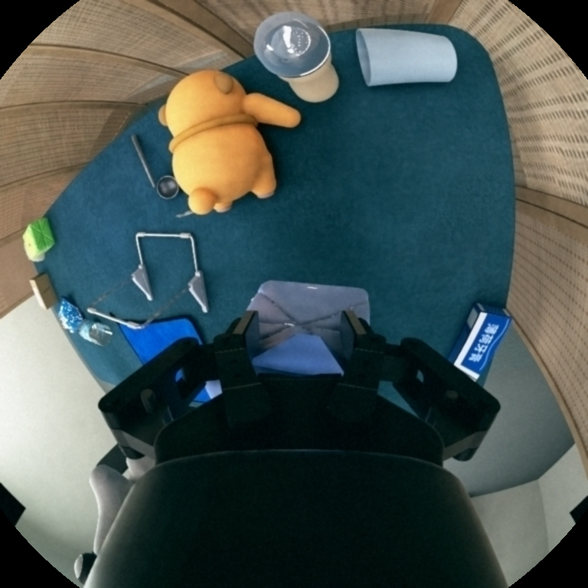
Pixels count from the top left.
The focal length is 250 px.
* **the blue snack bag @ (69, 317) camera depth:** 23.3 inches
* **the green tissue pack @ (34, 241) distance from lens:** 16.7 inches
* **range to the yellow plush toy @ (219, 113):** 8.0 inches
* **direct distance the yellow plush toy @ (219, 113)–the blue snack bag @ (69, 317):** 32.1 inches
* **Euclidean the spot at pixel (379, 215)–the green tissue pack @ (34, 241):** 33.7 inches
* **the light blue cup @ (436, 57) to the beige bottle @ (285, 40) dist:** 6.2 inches
